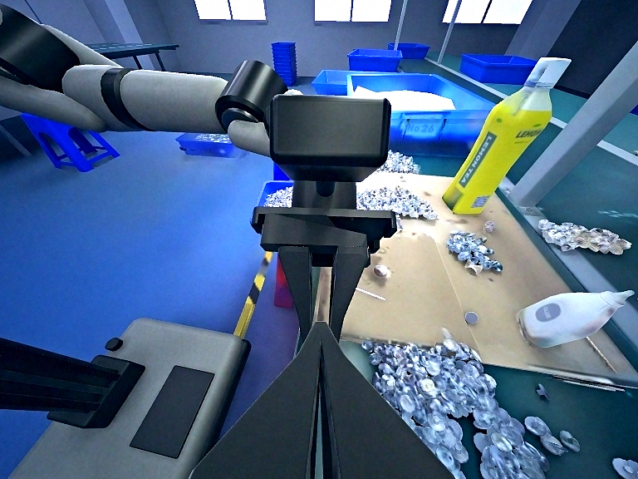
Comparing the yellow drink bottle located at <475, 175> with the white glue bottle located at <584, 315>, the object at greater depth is the yellow drink bottle.
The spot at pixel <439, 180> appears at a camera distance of 487 millimeters.
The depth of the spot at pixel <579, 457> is 179 millimeters.
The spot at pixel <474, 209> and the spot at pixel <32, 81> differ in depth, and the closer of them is the spot at pixel <32, 81>.
